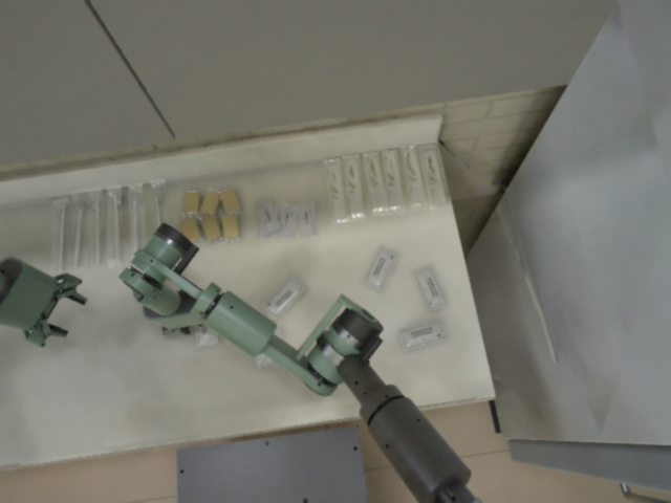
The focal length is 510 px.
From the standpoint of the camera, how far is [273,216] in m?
1.174

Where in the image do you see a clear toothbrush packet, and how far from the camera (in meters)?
[80, 268], 1.157 meters

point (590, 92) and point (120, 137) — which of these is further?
point (590, 92)

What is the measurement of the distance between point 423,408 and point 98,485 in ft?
4.497

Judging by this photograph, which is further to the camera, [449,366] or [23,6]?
[449,366]

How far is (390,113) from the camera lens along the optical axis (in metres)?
1.116

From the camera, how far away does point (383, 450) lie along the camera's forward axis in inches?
25.99

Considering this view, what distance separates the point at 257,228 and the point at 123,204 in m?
0.329

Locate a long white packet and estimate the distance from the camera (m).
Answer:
(338, 179), 1.196 m

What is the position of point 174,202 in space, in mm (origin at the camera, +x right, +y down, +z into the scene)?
(-377, -114, 1205)

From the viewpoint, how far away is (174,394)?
1.059 meters

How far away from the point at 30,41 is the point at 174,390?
81.5cm

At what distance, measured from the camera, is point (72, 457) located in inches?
40.60

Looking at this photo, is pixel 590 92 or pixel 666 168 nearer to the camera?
pixel 666 168

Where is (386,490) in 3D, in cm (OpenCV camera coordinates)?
(17.3, 81.5, 175.0)

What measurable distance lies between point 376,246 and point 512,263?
479mm

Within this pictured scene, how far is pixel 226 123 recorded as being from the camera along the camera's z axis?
51.5 centimetres

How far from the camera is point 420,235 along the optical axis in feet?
3.757

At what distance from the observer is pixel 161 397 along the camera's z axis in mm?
1058
